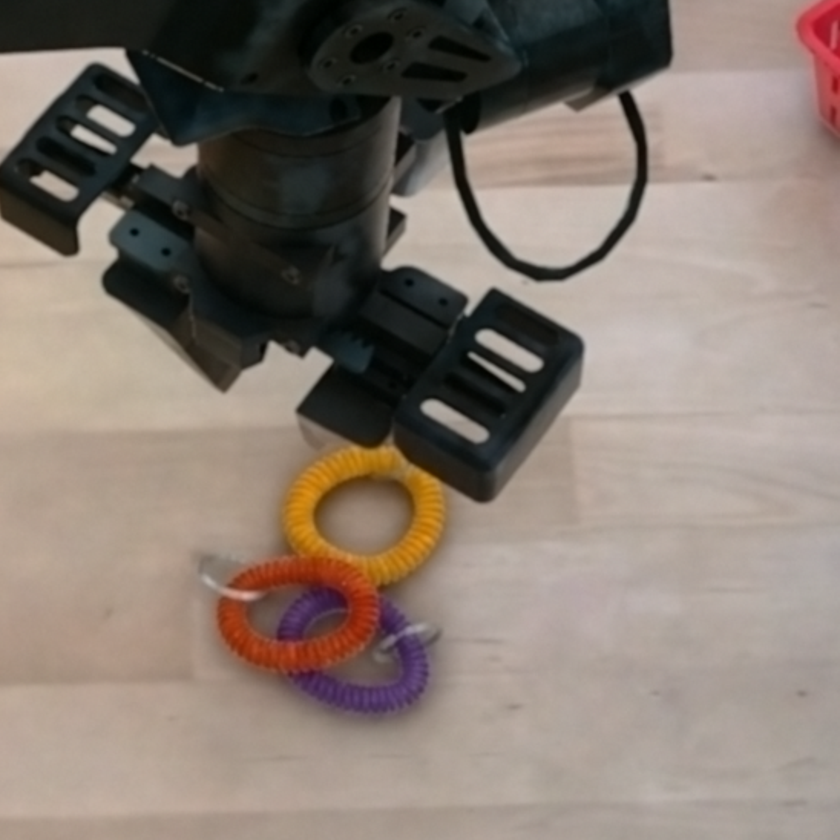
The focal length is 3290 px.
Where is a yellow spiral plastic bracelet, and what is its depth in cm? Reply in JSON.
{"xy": [425, 508], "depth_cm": 110.2}
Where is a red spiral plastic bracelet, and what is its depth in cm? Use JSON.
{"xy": [313, 566], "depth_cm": 108.7}
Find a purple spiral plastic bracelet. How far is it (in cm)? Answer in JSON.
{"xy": [351, 696], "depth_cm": 107.6}
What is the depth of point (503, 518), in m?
1.109
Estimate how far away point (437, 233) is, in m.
1.167
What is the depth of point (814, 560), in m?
1.096
